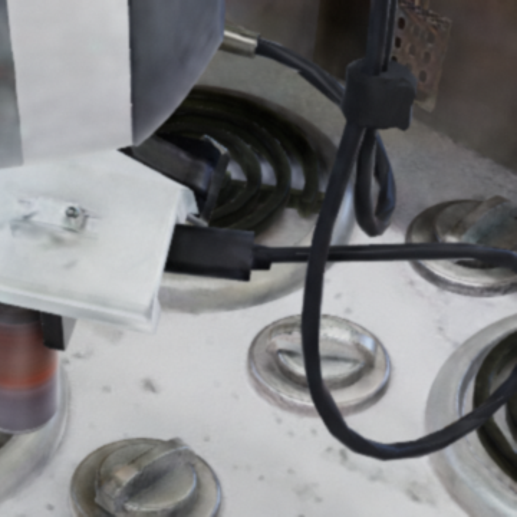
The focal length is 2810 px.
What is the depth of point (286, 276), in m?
1.06
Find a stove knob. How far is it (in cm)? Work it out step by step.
Position in the image: (121, 477)
Edges: (96, 477), (196, 477)
Apparent span = 196 - 96 = 100 px
Physical span: about 3.5 cm
Depth = focal length * physical span / apparent span = 2810 * 3.5 / 100 = 98.3 cm
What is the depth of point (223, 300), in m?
1.06
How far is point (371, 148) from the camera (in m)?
0.68
